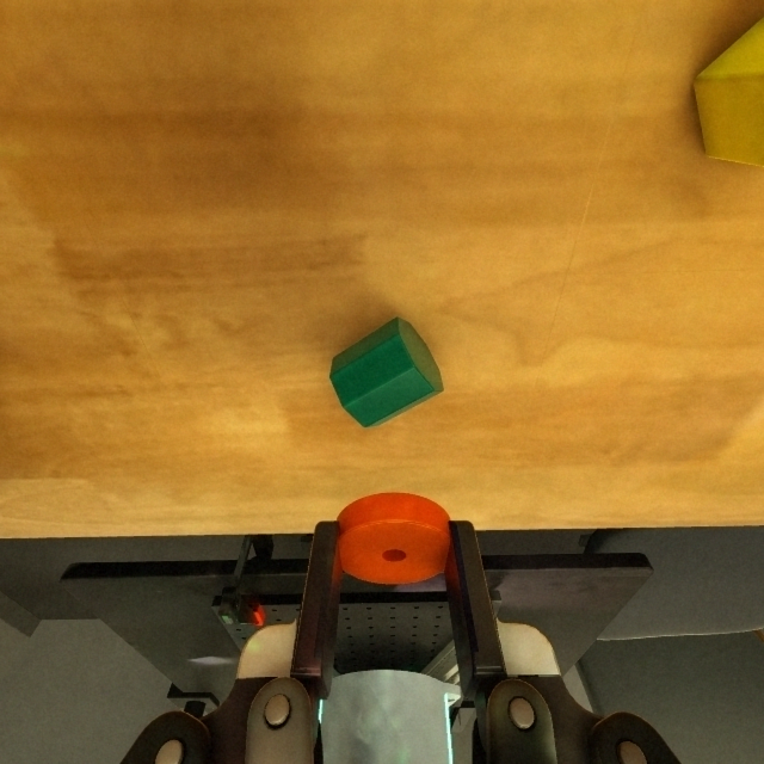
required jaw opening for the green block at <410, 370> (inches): 1.9
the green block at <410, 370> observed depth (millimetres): 152
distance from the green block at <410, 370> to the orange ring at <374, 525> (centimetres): 6.7
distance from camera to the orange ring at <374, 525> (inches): 4.1
